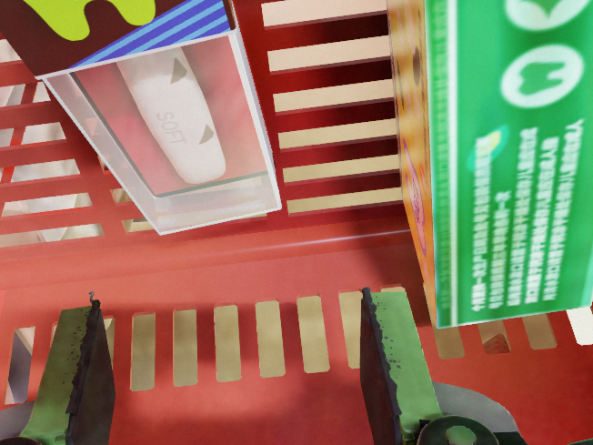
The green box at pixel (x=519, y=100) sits 15.7 centimeters from the camera.
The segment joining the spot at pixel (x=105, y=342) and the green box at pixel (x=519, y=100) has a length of 9.8 centimeters.
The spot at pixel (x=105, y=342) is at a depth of 15.3 centimeters.
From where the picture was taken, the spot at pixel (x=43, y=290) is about 26.1 centimeters away.
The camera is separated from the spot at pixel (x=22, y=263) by 26.3 centimeters.
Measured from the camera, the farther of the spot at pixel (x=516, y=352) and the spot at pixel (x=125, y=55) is the spot at pixel (x=516, y=352).
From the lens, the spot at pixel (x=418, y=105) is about 16.8 centimeters away.
